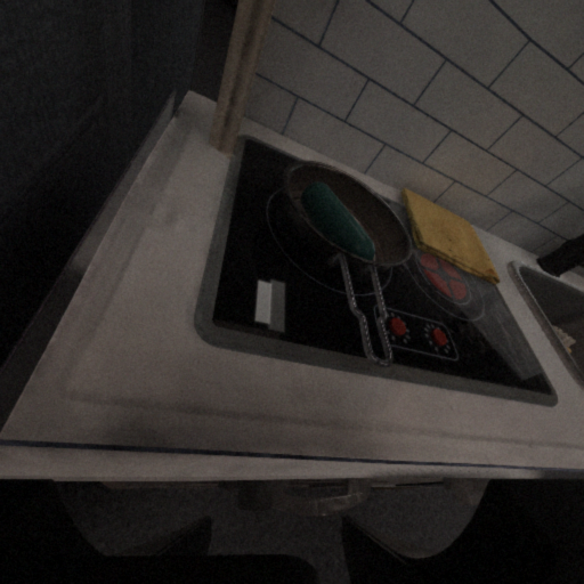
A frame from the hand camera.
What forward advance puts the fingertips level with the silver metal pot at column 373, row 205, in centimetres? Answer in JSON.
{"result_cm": 12.2}

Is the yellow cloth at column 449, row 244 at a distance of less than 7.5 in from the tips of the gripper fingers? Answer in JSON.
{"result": false}

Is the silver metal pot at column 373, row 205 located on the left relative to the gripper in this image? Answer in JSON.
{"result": false}

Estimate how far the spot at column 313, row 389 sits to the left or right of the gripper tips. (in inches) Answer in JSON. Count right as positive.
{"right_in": 0.7}

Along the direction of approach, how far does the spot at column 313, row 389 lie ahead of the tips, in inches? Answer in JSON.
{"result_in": 0.8}

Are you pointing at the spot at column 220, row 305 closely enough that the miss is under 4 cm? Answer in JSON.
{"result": false}

